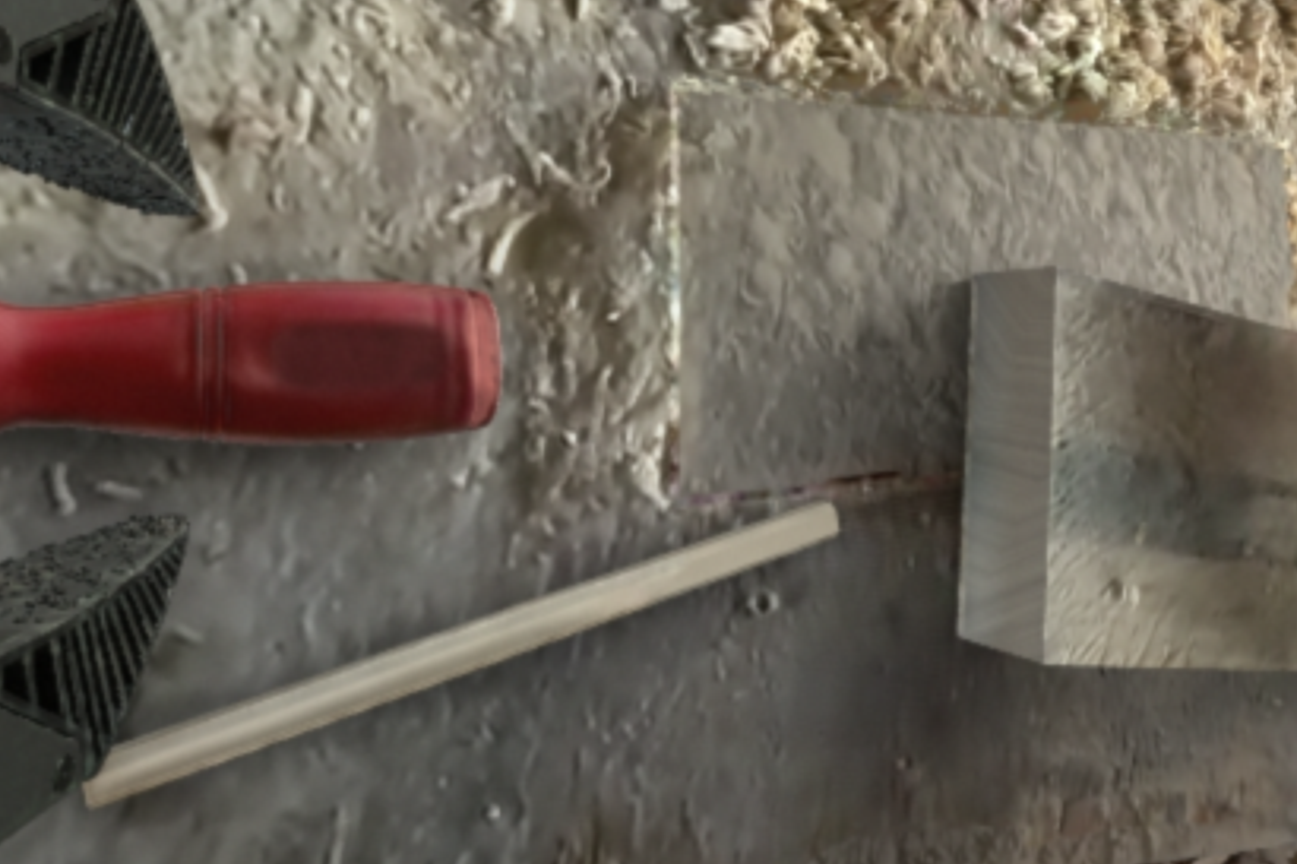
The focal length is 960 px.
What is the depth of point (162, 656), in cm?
21.3
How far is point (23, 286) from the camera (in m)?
0.21
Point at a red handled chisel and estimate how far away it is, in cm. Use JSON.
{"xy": [431, 365], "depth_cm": 21.7}
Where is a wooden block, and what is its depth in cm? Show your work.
Location: (1257, 476)
Edge pixels: (1239, 670), (1254, 320)
Size in pixels = sqrt((1254 - 1239)^2 + (670 - 320)^2) = 350 px
Physical size: about 11.9 cm
Distance from the camera = focal length * physical size / size in pixels = 960 * 11.9 / 350 = 32.6 cm
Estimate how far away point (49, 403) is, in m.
0.19
